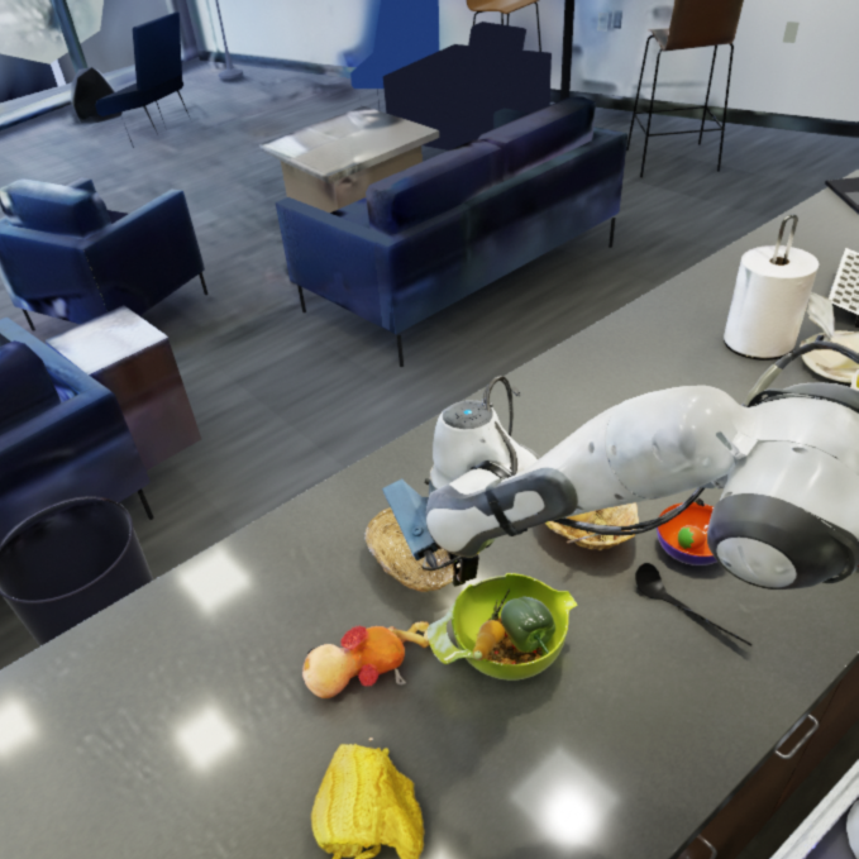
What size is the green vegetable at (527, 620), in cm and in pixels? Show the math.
True size ≈ 8.8 cm
Edge pixels: (524, 652), (530, 598)
Size in the image = √((530 − 524)² + (652 − 598)²) = 54 px
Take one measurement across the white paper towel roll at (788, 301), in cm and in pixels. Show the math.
True size ≈ 23.6 cm
Edge pixels: (731, 301), (830, 301)
Size in the image = 830 − 731 = 99 px
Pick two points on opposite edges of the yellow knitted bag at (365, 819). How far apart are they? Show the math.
True size ≈ 15.4 cm
Edge pixels: (311, 827), (421, 811)
Size in the image = √((421 − 311)² + (827 − 811)²) = 111 px
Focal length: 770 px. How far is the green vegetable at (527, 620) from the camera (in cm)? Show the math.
Distance from the camera = focal length × true size / size in the image = 770 × 8.8 / 54 = 125.5 cm
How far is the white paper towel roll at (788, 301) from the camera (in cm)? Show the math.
Distance from the camera = focal length × true size / size in the image = 770 × 23.6 / 99 = 183.6 cm
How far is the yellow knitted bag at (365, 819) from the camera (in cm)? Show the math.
Distance from the camera = focal length × true size / size in the image = 770 × 15.4 / 111 = 106.8 cm
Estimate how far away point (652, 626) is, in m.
1.30
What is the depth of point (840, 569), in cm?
66.5
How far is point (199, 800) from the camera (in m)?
1.16
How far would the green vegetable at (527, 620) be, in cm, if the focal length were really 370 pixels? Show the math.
Distance from the camera = focal length × true size / size in the image = 370 × 8.8 / 54 = 60.3 cm
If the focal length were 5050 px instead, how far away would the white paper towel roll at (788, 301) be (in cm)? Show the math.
Distance from the camera = focal length × true size / size in the image = 5050 × 23.6 / 99 = 1203.8 cm
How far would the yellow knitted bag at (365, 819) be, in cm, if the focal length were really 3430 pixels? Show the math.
Distance from the camera = focal length × true size / size in the image = 3430 × 15.4 / 111 = 475.9 cm
